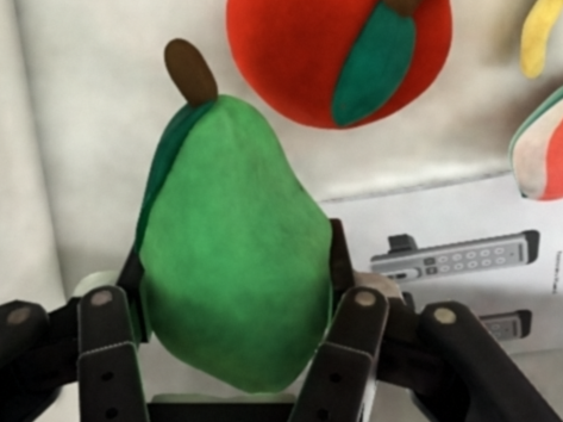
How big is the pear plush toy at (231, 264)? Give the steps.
Actual size ~ 7.5 cm
Opposite edges: (228, 383), (237, 98)
Size in the image = sqrt((237 - 228)**2 + (383 - 98)**2) = 285 px
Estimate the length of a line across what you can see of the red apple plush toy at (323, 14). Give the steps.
Actual size ~ 7.7 cm
Opposite edges: (226, 12), (452, 18)
Size in the image = sqrt((452 - 226)**2 + (18 - 12)**2) = 226 px
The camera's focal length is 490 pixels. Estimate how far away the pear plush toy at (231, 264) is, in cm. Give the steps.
Depth = focal length * actual size / size in the image = 490 * 7.5 / 285 = 12.9 cm
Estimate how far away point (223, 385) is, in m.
0.354
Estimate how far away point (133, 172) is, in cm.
26.1
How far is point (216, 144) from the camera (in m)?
0.123
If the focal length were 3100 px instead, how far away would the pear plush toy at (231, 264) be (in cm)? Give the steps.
Depth = focal length * actual size / size in the image = 3100 * 7.5 / 285 = 81.6 cm
